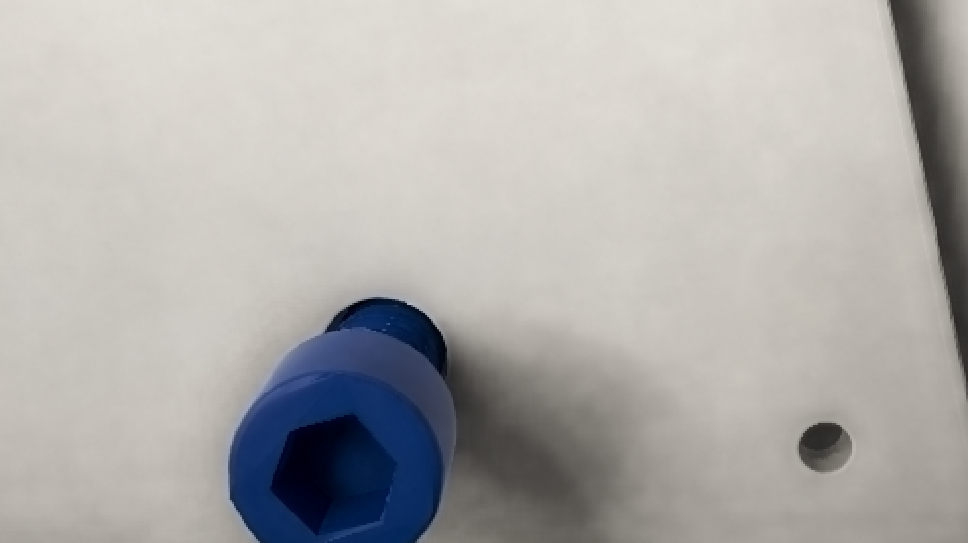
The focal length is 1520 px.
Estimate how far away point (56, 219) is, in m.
0.105
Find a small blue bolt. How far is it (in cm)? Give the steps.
Pixel: (347, 412)
Edges: (265, 380), (442, 493)
Size in the image = sqrt((442 - 265)^2 + (493 - 380)^2) = 210 px
Actual size ≈ 1.2 cm
Depth = focal length * actual size / size in the image = 1520 * 1.2 / 210 = 8.7 cm
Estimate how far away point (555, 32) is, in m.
0.103
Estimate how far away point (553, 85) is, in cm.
10.3
